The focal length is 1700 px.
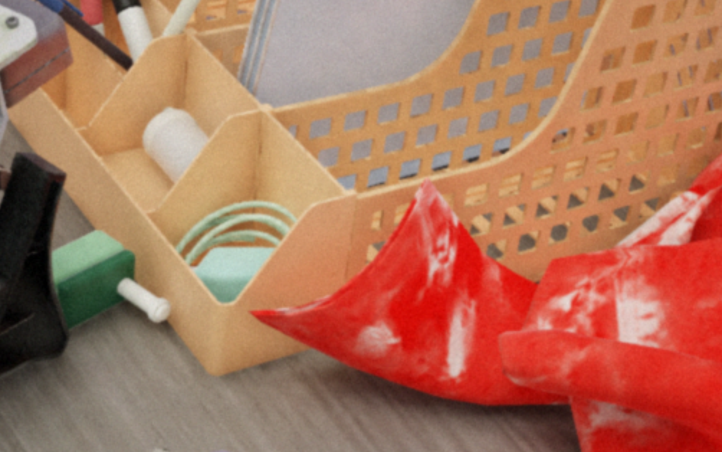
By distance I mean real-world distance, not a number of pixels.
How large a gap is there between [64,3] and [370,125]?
173 mm

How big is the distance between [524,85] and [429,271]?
200 millimetres

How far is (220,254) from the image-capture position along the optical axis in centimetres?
82.4

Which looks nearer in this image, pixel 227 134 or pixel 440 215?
pixel 440 215

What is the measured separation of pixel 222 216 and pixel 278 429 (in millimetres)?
132

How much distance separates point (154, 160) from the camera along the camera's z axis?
89.5cm

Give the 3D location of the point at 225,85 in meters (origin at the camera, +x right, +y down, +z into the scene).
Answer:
(-0.069, -0.071, 0.864)

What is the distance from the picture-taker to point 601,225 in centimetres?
90.1

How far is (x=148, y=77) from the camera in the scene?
890 millimetres

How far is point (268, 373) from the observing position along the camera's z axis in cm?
81.0

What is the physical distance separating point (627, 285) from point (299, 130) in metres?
0.183

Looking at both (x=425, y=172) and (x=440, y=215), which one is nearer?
(x=440, y=215)

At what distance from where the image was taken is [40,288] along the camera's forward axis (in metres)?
0.759

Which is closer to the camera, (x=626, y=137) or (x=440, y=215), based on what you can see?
(x=440, y=215)

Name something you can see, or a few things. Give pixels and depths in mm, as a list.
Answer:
- mint green charger (232, 268): 809 mm
- pale pen (190, 3): 877 mm
- green block (91, 288): 811 mm

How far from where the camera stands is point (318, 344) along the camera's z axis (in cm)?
77.3

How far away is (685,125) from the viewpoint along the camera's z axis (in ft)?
2.928

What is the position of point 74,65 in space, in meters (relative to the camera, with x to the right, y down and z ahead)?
(-0.161, -0.090, 0.950)
